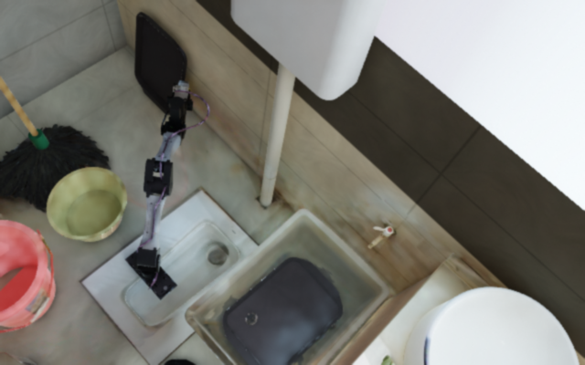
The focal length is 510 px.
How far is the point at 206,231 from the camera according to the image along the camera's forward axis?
216.6 centimetres

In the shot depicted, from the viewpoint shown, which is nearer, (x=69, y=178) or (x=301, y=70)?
(x=301, y=70)

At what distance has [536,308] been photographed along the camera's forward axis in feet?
4.188

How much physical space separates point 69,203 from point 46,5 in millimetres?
762

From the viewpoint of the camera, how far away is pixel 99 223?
6.637ft

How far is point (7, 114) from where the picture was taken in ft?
7.174

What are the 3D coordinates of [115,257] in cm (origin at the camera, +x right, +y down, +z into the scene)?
(-68.2, 29.1, 197.2)

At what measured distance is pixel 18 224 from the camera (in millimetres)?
1704

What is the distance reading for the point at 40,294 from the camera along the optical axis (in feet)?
5.651

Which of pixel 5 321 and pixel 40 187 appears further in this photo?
pixel 40 187

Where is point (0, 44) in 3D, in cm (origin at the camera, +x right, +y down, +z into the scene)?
(-109.3, -51.8, 191.4)

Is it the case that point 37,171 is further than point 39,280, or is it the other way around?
point 37,171

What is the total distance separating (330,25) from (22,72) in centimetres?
158.8

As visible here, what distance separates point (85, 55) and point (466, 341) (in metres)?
1.934

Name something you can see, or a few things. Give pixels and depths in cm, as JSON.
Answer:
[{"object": "olive tub", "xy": [98, 206], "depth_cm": 205.3}, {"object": "pink plastic bucket", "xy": [19, 307], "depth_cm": 157.7}, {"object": "black tray", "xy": [152, 52], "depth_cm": 214.2}, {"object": "rectangular container", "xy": [291, 295], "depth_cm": 186.8}]

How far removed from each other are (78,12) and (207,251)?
111.0cm

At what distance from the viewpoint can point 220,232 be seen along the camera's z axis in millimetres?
2093

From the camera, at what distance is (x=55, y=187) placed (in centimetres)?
192.9
